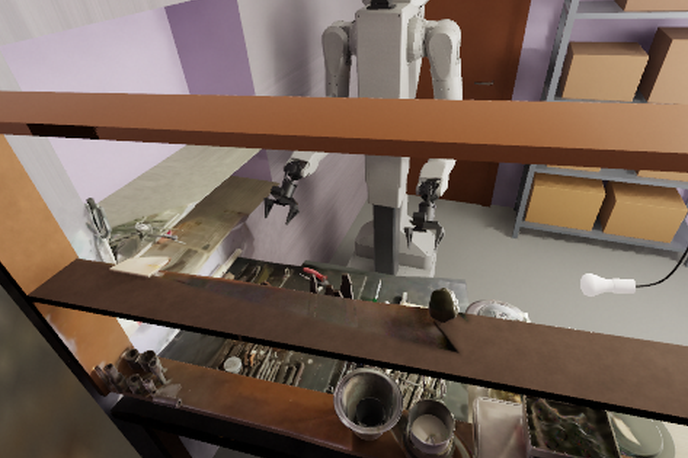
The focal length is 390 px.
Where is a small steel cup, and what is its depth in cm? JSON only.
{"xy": [421, 406], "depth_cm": 91.4}
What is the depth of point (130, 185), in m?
1.520
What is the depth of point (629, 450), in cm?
96.3
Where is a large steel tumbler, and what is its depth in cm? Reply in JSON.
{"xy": [384, 383], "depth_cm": 95.9}
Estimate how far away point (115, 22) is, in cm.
137.8
